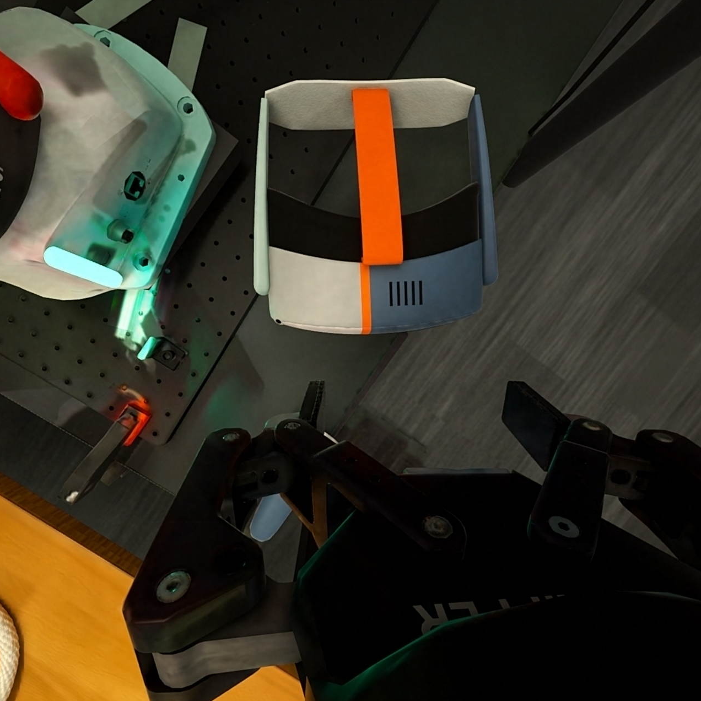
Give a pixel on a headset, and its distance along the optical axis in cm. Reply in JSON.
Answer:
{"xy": [412, 263], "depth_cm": 22.5}

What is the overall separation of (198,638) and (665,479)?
0.14 m

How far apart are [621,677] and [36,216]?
300 millimetres

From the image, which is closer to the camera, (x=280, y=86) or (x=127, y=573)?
(x=280, y=86)

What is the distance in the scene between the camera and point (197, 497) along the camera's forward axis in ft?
0.27

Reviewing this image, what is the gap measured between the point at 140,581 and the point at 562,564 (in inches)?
3.12

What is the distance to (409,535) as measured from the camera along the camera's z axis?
0.07 m

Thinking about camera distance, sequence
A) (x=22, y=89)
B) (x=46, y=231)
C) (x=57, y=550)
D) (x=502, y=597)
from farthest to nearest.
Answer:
(x=57, y=550), (x=46, y=231), (x=22, y=89), (x=502, y=597)

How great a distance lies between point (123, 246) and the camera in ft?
0.92

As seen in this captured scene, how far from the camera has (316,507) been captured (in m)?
0.10

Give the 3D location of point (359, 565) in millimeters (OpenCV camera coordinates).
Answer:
(2, 43, 68)

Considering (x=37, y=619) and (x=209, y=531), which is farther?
(x=37, y=619)

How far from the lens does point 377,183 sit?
0.22 meters

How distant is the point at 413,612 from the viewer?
5.9cm

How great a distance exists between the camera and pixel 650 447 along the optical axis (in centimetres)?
10.5

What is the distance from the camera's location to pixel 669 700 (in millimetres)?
28

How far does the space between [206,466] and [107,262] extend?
26.0 centimetres

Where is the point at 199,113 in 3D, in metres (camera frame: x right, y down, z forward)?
(-0.126, -0.197, 0.284)
